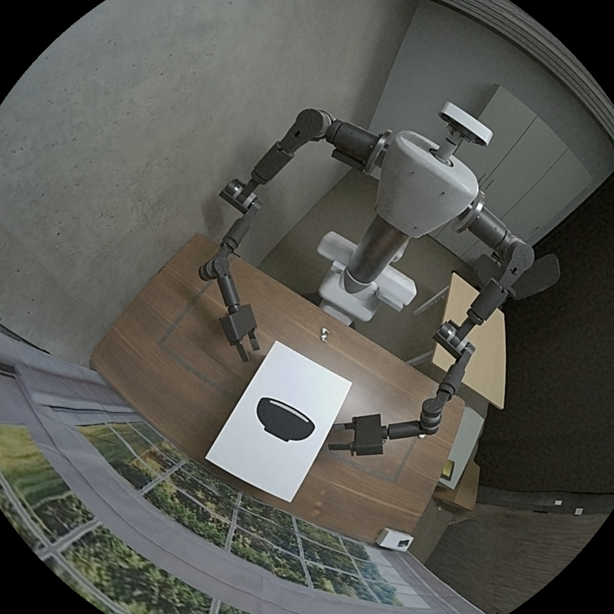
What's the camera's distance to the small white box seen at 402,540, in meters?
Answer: around 0.628 metres
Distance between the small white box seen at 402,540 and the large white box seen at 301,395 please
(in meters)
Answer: around 0.758 metres
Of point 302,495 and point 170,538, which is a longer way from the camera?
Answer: point 302,495
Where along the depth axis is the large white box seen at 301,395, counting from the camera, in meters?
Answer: around 0.669 metres
